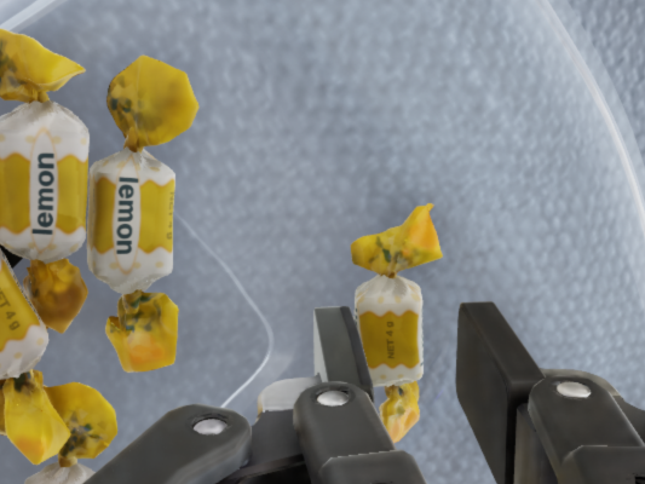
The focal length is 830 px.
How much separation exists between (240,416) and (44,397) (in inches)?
1.89

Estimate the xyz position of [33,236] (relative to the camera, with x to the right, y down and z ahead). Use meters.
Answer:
(-0.049, -0.001, 0.138)

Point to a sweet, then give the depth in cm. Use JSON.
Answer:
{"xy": [389, 352], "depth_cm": 17.9}

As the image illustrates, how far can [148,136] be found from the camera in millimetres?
144

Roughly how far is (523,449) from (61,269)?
0.083 metres

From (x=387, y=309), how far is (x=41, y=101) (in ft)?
0.266

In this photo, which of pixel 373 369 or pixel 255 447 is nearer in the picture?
pixel 255 447

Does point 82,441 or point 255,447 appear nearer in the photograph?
point 255,447

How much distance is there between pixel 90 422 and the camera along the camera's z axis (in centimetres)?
15.6

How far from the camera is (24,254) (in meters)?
0.141

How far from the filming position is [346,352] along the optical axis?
0.147 metres

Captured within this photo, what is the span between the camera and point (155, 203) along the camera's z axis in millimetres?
147

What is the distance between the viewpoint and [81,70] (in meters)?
0.135

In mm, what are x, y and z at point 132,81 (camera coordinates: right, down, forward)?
(-33, -28, 146)

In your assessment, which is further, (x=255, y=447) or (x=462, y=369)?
(x=462, y=369)

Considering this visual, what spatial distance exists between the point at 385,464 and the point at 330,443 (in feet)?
0.043

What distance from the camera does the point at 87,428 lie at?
0.513 feet

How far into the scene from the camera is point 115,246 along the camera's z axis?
0.145 m
